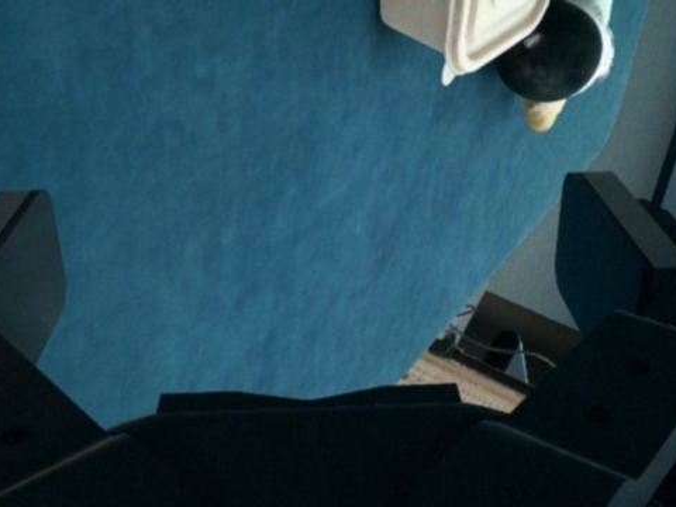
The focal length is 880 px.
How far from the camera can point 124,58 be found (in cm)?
34.5

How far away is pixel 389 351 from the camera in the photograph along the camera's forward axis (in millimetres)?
736

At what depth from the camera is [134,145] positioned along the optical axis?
369 millimetres

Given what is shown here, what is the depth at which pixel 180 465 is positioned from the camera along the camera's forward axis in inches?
3.14

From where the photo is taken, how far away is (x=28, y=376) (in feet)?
0.27

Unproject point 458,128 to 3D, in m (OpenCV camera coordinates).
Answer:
(0.092, -0.096, 0.673)

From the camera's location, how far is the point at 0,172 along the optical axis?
0.32 metres

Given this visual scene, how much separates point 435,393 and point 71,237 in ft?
0.96

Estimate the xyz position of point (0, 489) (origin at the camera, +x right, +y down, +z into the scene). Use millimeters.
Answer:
(-26, 18, 68)

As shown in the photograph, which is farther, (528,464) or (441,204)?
(441,204)

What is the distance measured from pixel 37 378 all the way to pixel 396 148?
1.708ft

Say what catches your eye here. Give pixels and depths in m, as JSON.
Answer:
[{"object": "beige rectangular container lid", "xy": [492, 21], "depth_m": 0.491}]

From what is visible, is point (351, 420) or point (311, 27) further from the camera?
point (311, 27)

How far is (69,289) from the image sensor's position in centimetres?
37.0

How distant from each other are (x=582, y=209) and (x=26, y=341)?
0.09 metres

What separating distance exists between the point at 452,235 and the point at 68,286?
445mm

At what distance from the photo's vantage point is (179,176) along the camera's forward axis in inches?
15.88

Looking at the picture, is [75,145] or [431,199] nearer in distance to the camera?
[75,145]
